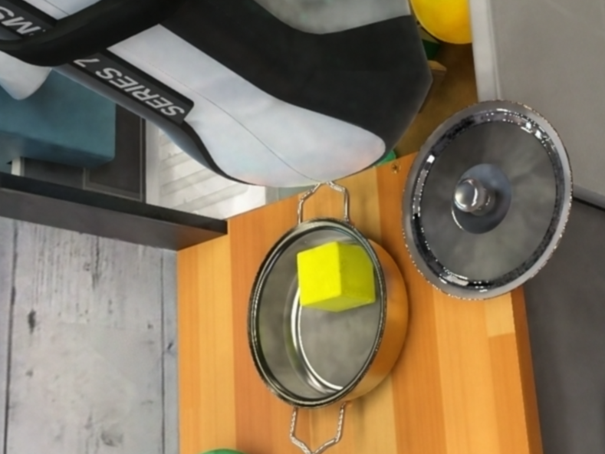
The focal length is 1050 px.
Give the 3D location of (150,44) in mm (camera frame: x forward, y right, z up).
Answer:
(299, -43, 52)

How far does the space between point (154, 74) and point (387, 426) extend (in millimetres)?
285

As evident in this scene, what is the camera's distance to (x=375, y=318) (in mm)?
560

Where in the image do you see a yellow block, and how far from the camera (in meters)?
(338, 269), 0.543 meters

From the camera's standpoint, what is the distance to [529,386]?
497 millimetres

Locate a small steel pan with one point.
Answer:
(295, 339)

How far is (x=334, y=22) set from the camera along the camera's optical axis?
352 mm

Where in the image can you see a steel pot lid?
(497, 185)

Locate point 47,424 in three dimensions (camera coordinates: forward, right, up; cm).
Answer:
(59.2, -14.3, -11.1)

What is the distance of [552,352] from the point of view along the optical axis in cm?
54.7

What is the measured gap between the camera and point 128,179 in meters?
0.71

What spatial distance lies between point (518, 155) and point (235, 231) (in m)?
0.21

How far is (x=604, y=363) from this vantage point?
0.58 meters

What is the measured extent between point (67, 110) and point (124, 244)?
0.295ft

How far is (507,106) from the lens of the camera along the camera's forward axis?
52.0 centimetres

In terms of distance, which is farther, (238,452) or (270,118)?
(238,452)

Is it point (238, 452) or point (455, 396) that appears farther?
point (238, 452)

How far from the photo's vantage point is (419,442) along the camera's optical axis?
1.729ft

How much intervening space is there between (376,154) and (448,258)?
0.15 metres

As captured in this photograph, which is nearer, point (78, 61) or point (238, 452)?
point (78, 61)
